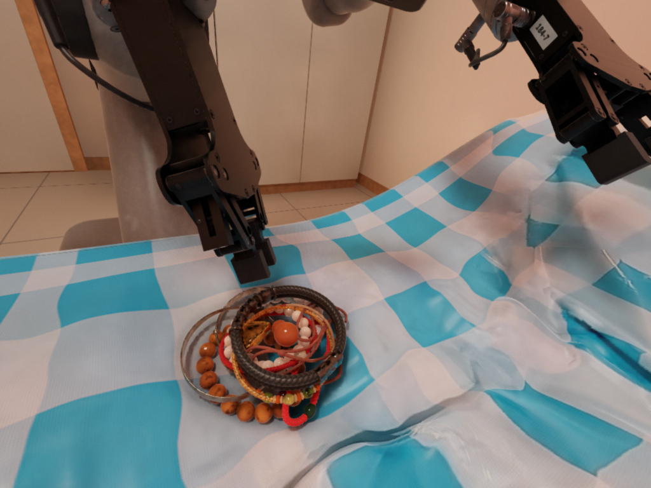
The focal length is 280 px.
How far is the red braided string bracelet located at (309, 412) from where the picture was taken? (in centimeters) -> around 16.1 cm
So how far away from us is the dark red cord necklace located at (250, 342) in this picture? (in centimeters) -> around 17.1 cm
Is the surface at (514, 152) nearer the camera than the surface at (142, 2), or is it the reverse? -> the surface at (142, 2)
Report the point-to-point distance between the thin braided cord bracelet located at (308, 391) and the thin metal bangle located at (184, 344). (in centimeters) -> around 8.2 cm
Is the thin braided cord bracelet located at (308, 391) more than 40 cm from where the picture was taken? -> nope
